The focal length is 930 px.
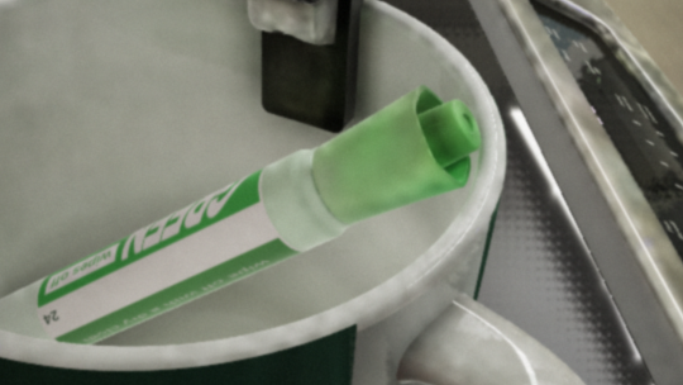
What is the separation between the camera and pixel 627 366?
0.288 m

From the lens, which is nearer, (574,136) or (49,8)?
(49,8)

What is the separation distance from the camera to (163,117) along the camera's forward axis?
23.5 cm

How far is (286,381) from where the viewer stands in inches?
5.16

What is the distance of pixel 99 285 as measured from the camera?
192mm

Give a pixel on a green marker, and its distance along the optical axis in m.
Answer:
(252, 243), 0.174 m

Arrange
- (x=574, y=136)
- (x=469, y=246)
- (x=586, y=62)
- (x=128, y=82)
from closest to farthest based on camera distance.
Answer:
(x=469, y=246)
(x=128, y=82)
(x=574, y=136)
(x=586, y=62)

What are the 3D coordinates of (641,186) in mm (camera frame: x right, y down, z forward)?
(128, -2, 399)

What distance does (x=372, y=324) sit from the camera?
13.3cm

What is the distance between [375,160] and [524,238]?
18.6 cm

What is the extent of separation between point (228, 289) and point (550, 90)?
0.221 meters

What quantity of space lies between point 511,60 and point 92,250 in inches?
10.22

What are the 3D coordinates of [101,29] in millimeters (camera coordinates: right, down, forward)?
(-55, -38, 215)

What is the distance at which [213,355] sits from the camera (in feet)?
0.409

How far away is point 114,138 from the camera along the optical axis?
0.233 meters

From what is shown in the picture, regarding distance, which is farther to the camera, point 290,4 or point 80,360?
point 290,4

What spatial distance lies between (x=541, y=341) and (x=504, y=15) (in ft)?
0.770

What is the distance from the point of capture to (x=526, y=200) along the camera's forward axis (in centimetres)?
35.3
